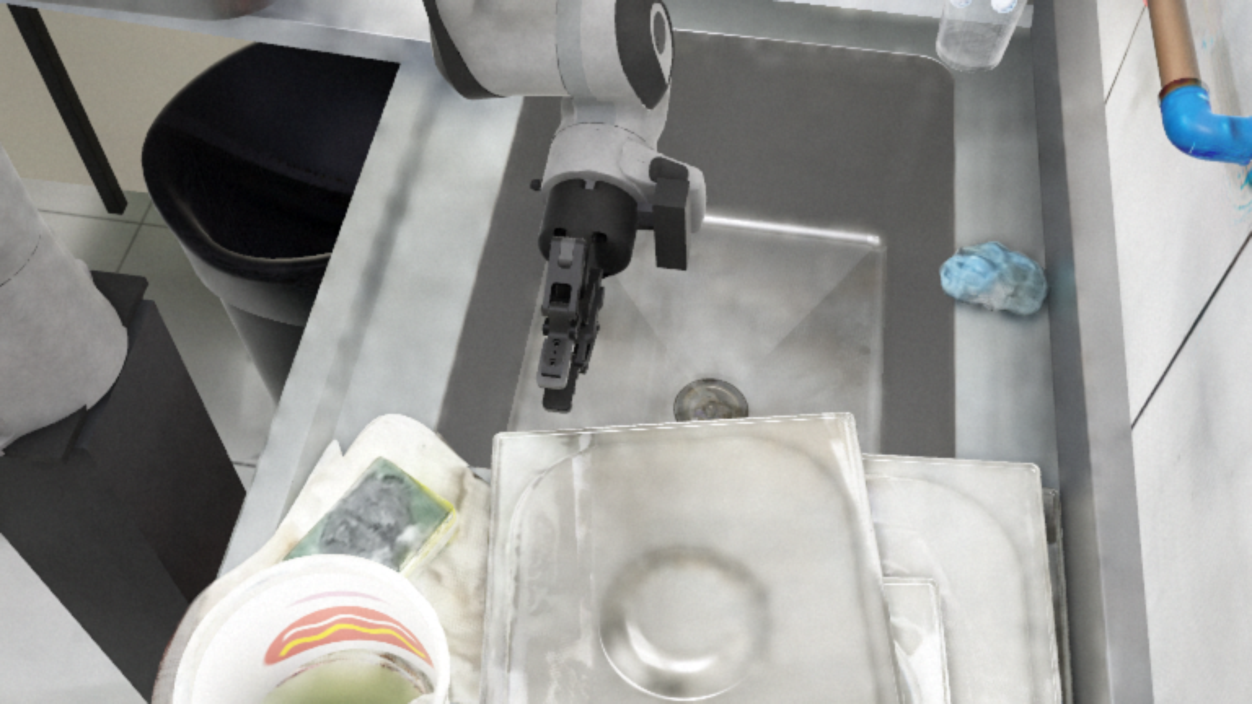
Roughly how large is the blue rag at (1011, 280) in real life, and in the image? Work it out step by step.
Real span ~ 8.7 cm
Edge pixels: (944, 262), (1051, 291)
Span in pixels = sqrt((1051 - 944)**2 + (291 - 262)**2) = 111 px
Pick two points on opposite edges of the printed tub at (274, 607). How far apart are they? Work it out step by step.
Real span ~ 14.1 cm
Edge pixels: (195, 629), (443, 629)
Span in pixels = 443 - 195 = 248 px
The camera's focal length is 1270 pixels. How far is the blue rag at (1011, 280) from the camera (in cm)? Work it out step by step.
Depth = focal length * real span / span in pixels = 1270 * 8.7 / 111 = 99.5 cm
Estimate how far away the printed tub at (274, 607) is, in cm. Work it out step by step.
Depth = focal length * real span / span in pixels = 1270 * 14.1 / 248 = 72.2 cm
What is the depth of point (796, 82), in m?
1.238
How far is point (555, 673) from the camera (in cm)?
80.4
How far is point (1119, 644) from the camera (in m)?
0.783
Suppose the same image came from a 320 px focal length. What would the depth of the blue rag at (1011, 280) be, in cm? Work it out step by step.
Depth = focal length * real span / span in pixels = 320 * 8.7 / 111 = 25.1 cm
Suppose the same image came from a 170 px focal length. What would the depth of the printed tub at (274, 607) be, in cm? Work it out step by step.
Depth = focal length * real span / span in pixels = 170 * 14.1 / 248 = 9.7 cm
